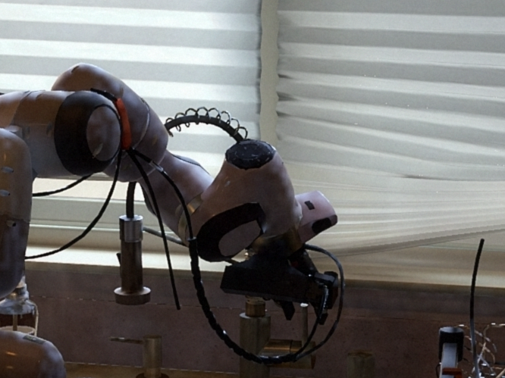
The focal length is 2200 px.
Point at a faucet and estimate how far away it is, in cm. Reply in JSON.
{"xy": [135, 229], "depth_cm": 319.1}
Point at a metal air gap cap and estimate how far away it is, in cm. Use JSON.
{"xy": [361, 366], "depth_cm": 334.0}
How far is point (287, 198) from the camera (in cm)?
311.0
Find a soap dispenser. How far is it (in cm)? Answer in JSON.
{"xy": [151, 357], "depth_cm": 339.8}
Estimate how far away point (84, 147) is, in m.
2.707
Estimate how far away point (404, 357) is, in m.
3.417
